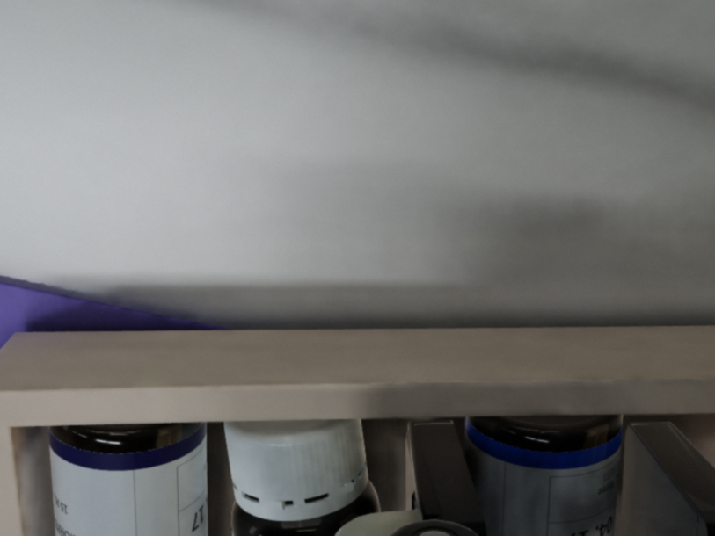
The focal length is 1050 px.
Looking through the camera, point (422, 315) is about 17.7 centimeters away.
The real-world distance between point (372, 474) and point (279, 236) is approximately 4.4 centimeters.
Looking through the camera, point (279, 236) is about 17.2 centimeters away.
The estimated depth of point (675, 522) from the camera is 14.4 centimeters.
